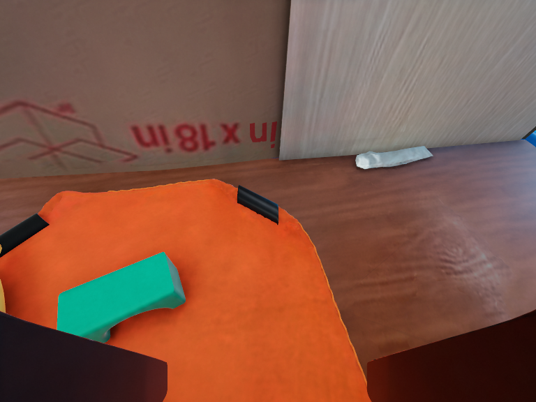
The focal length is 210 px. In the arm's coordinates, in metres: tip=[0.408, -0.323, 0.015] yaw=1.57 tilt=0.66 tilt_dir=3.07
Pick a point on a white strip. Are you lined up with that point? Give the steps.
White strip: pixel (385, 157)
Going straight down, the gripper lands at: (261, 372)
Gap right in the picture ≈ 0.155 m
Gap up in the picture ≈ 0.214 m
Picture right, in the arm's axes = (cos(yaw), sin(yaw)) = (cos(1.57), sin(1.57)) = (0.001, 1.000)
Picture up, in the arm's axes = (-sin(yaw), cos(yaw)) = (-1.000, 0.001)
Move = gap right · picture right + gap up · picture up = 0.155 · (0.001, 1.000) + 0.214 · (-1.000, 0.001) = (-0.214, 0.155) m
Goal = tip + move = (0.408, -0.323) + (-0.214, 0.155) = (0.194, -0.168) m
Length of the move = √((-0.214)² + 0.155²) = 0.264 m
Lined up (within 0.02 m)? 0.264 ≥ 0.02, so no
